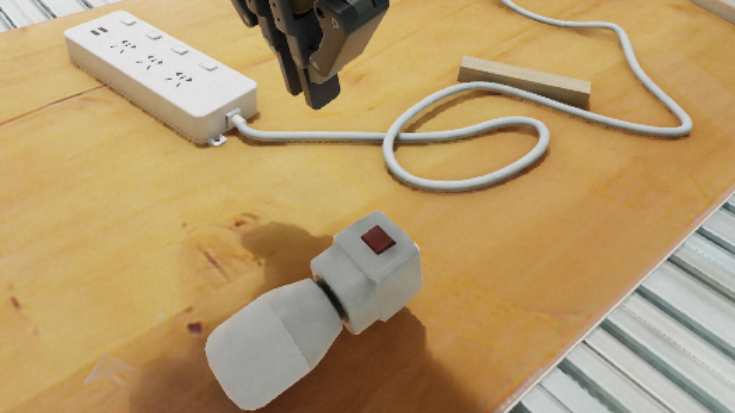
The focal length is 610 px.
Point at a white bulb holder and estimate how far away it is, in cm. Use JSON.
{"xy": [370, 282], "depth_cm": 32.6}
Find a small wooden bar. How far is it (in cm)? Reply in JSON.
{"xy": [539, 86], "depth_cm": 57.6}
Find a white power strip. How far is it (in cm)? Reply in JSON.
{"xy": [214, 105], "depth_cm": 50.9}
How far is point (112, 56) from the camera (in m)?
0.57
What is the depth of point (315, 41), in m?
0.33
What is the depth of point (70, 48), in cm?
60.3
